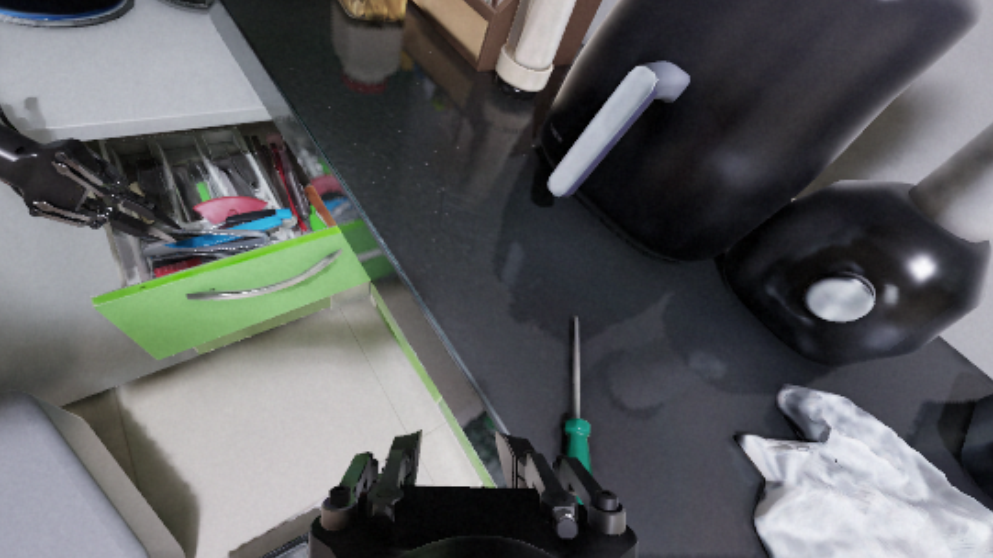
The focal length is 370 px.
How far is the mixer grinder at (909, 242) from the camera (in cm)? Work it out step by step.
Actual span ~ 14.0 cm
Endpoints: (881, 181), (948, 328)
Apparent span = sqrt((948 - 881)**2 + (328 - 181)**2) = 162 px
Depth = focal length * actual span / apparent span = 370 * 14.0 / 162 = 32.0 cm
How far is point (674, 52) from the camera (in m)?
0.32
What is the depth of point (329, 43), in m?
0.50
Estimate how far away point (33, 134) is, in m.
0.45
